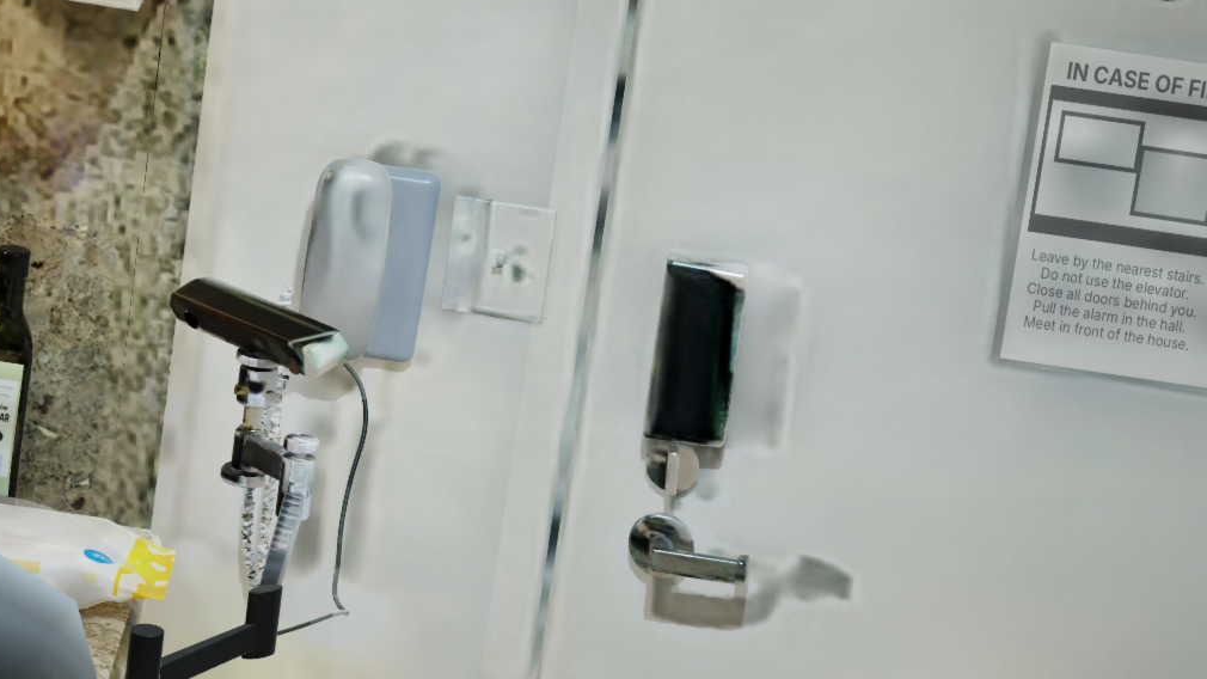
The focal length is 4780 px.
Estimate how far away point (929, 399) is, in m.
4.464
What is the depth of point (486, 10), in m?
4.396
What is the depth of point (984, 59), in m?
4.372
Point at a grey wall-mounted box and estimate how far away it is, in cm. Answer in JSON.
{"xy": [363, 228], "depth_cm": 438.4}
